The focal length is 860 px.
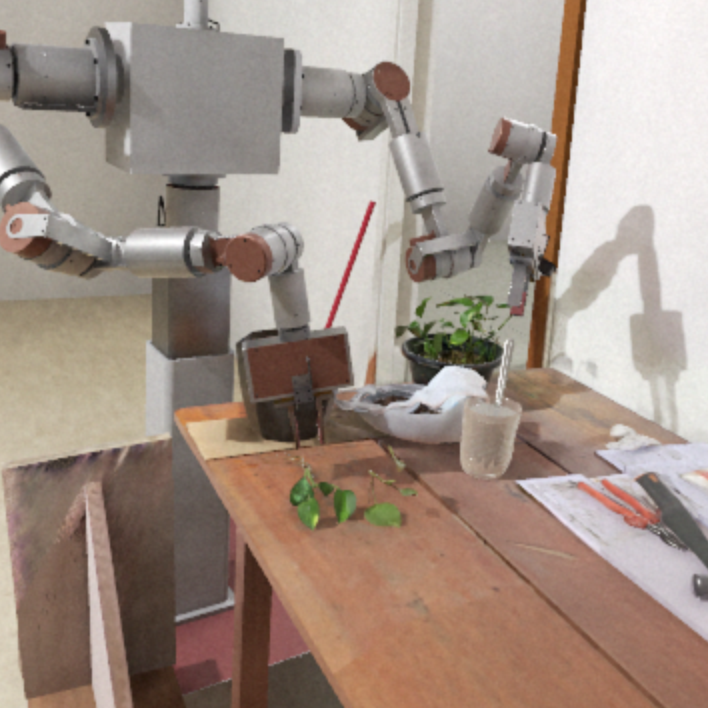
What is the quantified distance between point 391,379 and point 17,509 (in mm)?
1659

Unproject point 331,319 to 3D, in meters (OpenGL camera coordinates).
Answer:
(-0.072, 0.113, -2.762)

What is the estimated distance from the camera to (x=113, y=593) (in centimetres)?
127.2

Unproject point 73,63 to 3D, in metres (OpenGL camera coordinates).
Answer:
(-0.475, 0.494, -1.474)

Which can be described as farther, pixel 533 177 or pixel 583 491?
pixel 533 177

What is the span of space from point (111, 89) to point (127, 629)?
0.885 meters

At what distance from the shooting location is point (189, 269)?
1.243m

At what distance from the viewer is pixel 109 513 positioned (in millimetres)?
1397

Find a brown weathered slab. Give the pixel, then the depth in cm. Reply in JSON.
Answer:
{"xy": [41, 615], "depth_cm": 140.3}

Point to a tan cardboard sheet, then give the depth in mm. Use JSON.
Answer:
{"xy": [221, 437], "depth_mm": 1473}

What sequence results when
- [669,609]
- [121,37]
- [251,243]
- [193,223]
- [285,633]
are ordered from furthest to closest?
[285,633] > [193,223] > [121,37] > [251,243] > [669,609]

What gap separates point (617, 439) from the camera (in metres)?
1.521

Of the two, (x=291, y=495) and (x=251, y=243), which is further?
(x=291, y=495)

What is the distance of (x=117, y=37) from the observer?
1533mm

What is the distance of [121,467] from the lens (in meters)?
1.383

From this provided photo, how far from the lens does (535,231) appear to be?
54.15 inches

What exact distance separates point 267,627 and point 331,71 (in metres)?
1.059

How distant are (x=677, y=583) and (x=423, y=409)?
59.2 cm

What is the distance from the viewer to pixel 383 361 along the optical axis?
2843 mm

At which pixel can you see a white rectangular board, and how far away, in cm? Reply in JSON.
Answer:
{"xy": [635, 555], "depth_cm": 114.9}
